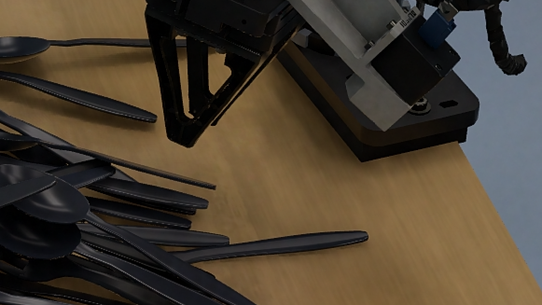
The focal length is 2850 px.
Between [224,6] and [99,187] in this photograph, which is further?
[99,187]

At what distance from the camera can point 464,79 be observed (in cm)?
289.7

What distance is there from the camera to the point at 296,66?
155.1cm

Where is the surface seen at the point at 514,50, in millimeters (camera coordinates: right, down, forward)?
(252, -105, 2946)

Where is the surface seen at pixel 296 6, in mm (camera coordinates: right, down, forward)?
(12, -69, 1357)

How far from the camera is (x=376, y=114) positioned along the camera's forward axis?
137.3 cm

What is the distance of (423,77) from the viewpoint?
4.454 feet

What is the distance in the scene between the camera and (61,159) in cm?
146.9

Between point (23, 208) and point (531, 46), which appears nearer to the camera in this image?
point (23, 208)

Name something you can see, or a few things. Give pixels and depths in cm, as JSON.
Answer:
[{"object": "black spoon", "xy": [5, 139], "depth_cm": 144.5}]

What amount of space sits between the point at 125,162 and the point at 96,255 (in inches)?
3.41

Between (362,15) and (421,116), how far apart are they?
0.436 feet

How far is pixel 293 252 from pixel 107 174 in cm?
10.2

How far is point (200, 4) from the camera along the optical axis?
1.346 m

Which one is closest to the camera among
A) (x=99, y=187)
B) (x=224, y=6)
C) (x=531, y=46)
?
(x=224, y=6)

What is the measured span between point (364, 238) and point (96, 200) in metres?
0.138

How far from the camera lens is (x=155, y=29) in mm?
1388

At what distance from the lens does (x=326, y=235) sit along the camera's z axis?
1.439 m
